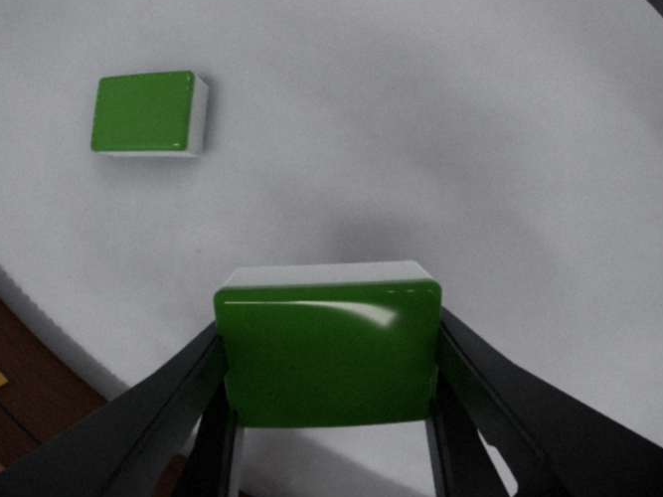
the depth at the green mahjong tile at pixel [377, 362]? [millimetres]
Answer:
86 millimetres.
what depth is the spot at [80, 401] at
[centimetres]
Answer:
I'd estimate 17.8 centimetres.
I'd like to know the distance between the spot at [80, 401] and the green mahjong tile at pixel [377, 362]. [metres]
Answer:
About 0.192 metres apart.
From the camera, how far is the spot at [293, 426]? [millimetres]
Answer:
It's about 89 millimetres away.
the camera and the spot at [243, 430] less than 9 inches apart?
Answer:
yes
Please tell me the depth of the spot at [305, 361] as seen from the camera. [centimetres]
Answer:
It's about 8.5 centimetres away.
